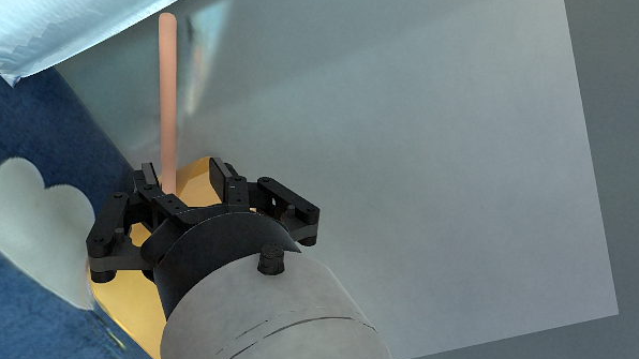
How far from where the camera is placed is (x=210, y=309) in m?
0.189

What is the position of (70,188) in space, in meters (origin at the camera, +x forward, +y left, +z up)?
(0.454, 0.225, -0.008)

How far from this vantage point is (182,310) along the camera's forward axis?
7.80 inches

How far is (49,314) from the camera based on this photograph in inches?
18.14

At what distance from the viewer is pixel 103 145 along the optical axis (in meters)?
0.513

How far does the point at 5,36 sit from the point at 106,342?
11.23 inches

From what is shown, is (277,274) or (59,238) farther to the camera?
(59,238)

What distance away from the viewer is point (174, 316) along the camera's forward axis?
0.201 metres

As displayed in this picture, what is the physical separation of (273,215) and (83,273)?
0.719 ft

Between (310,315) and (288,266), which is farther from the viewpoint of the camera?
(288,266)

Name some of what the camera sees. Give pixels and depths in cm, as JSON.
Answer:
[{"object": "long pink stick", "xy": [169, 44], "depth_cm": 33.0}]

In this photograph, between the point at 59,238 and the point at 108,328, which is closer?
the point at 59,238

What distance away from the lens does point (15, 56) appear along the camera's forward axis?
41.8 centimetres

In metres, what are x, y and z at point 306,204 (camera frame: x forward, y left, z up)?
(0.318, 0.009, -0.016)

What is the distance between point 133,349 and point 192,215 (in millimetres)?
284

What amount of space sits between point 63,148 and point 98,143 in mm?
45

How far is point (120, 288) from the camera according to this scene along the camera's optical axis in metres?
0.414

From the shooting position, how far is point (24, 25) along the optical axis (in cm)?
40.1
